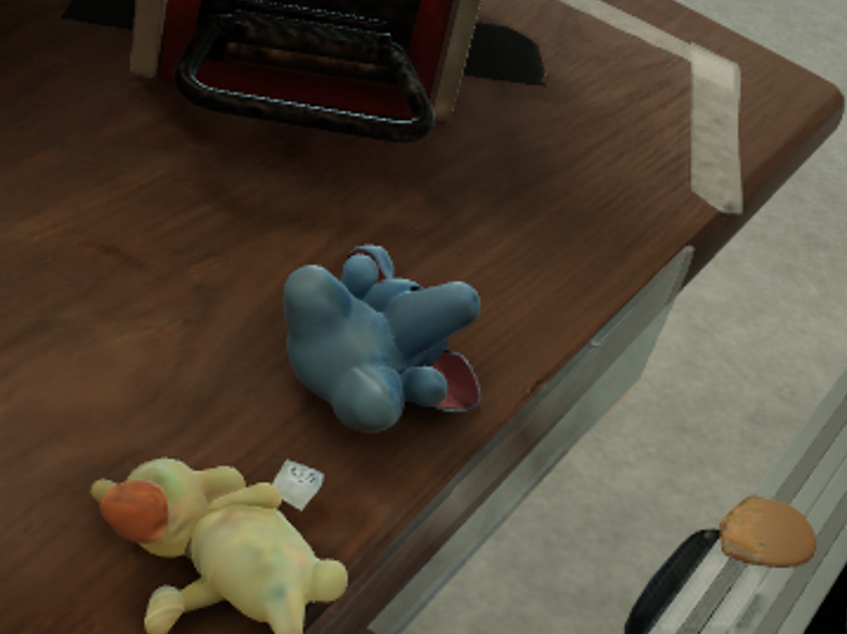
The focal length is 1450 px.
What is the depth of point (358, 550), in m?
0.444
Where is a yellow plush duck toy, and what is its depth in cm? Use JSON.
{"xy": [195, 526], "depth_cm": 41.4}
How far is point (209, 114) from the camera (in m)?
0.591
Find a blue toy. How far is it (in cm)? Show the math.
Position in the image: (341, 341)
Opposite edges: (286, 339), (448, 339)
Span in pixels = 448 − 286 = 162 px
Real span ≈ 5.3 cm
Distance from the camera = focal length × real span / span in pixels = 1450 × 5.3 / 162 = 47.4 cm
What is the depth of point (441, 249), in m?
0.565
